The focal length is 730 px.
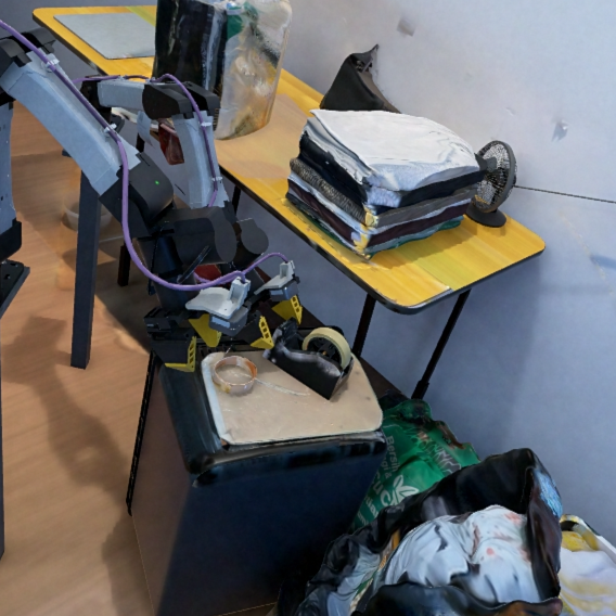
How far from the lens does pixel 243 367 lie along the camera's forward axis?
4.504ft

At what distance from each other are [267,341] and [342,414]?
19.3cm

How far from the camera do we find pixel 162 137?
1.89m

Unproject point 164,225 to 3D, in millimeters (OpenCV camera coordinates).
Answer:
(-183, -106, 931)

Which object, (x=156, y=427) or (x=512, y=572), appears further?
(x=156, y=427)

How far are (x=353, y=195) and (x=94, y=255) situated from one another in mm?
741

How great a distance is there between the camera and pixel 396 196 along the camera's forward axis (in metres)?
1.41

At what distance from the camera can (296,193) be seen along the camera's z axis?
1.56m

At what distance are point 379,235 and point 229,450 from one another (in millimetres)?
536

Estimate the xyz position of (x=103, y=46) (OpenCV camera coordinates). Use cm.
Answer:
(-57.0, -73.0, 203.2)

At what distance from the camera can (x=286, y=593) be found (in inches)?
58.55

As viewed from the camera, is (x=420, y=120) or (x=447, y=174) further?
(x=420, y=120)

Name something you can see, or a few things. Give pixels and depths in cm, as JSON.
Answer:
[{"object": "black tape dispenser", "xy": [326, 379], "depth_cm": 135.0}, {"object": "beige board", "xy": [244, 419], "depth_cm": 127.8}, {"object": "folded black trousers", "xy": [398, 199], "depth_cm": 141.2}, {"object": "black plastic crate", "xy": [296, 493], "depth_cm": 134.0}, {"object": "folded white garment", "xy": [359, 149], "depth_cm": 144.0}]

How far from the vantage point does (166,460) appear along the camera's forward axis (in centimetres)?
135.4

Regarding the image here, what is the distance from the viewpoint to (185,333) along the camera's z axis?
0.98 meters

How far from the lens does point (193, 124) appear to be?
131.9 centimetres

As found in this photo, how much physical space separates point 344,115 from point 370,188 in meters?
0.24

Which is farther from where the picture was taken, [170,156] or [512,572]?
[170,156]
